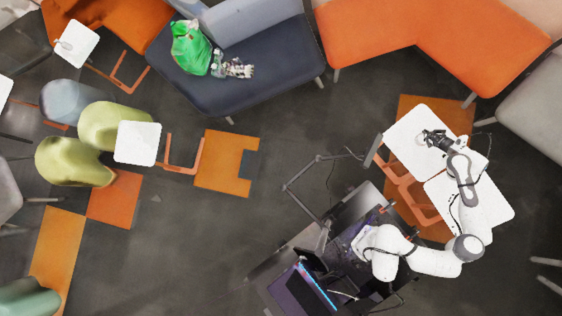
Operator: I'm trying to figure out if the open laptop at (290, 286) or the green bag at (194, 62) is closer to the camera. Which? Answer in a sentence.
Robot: That's the open laptop.
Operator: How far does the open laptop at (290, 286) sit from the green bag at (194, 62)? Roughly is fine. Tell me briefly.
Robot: Around 178 cm, point to point.
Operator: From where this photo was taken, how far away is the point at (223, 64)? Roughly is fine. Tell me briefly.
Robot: Looks like 223 cm.
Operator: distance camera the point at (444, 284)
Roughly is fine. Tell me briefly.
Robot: Approximately 207 cm.
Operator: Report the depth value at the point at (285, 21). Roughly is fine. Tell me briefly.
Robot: Approximately 215 cm.
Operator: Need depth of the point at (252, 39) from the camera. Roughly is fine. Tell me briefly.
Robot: Depth: 219 cm.
